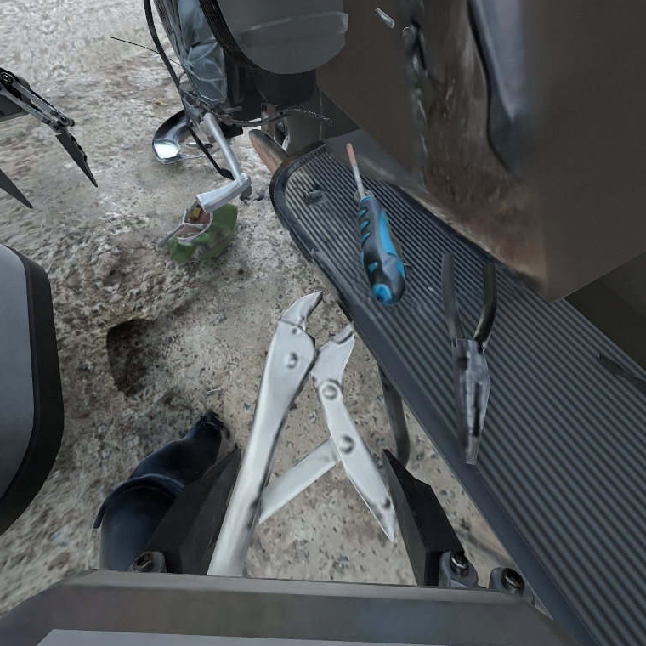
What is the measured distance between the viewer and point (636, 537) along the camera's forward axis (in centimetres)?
15.0

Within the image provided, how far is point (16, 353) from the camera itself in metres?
0.406

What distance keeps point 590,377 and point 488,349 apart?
7.3 cm

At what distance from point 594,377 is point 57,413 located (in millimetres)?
694

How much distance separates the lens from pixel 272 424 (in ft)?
0.446

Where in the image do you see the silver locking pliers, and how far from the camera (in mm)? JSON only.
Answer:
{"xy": [273, 402], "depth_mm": 141}

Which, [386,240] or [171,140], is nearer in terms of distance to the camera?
[386,240]

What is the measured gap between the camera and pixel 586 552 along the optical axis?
0.484ft

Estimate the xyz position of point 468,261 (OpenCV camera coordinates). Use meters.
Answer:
(0.137, -0.058, 0.236)

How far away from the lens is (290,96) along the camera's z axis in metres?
0.395

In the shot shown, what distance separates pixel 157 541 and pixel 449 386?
0.184 metres

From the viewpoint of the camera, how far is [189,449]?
368 millimetres

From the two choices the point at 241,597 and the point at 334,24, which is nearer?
the point at 241,597

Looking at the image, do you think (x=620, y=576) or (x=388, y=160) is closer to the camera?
(x=620, y=576)

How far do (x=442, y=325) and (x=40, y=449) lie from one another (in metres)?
0.585

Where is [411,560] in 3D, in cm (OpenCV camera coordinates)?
(3.3, 8.8, 9.4)

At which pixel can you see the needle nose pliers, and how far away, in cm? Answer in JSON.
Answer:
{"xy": [467, 377], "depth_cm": 17.0}

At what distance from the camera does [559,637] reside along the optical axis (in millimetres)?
16

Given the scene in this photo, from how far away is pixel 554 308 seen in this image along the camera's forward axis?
214 mm
